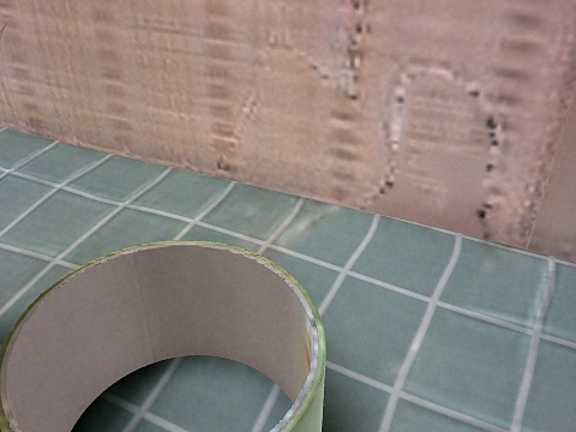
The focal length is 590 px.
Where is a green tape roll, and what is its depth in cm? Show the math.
Pixel: (36, 375)
Opposite edges: (7, 336), (325, 336)
Size in the image = 325 − 7 = 318 px
True size ≈ 8.4 cm
Depth = focal length × true size ÷ size in the image = 590 × 8.4 ÷ 318 = 15.6 cm
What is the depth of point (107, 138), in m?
0.341
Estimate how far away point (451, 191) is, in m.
0.272
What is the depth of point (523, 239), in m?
0.272
